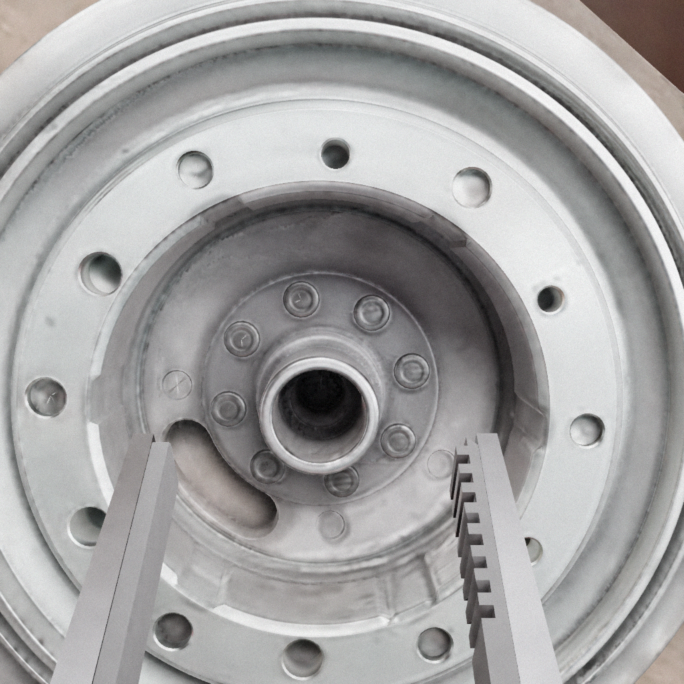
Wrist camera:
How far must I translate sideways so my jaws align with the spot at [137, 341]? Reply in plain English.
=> My estimate is 5.0 cm to the left.
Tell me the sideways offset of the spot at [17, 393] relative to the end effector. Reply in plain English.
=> Best guess: 6.9 cm to the left.
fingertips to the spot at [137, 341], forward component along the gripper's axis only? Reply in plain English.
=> Roughly 6.8 cm.
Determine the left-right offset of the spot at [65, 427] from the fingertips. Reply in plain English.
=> About 5.8 cm to the left, I think.
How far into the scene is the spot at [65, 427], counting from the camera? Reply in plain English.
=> 17.8 cm from the camera.
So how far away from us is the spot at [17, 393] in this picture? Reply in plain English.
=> The spot at [17, 393] sits about 17.7 cm away.
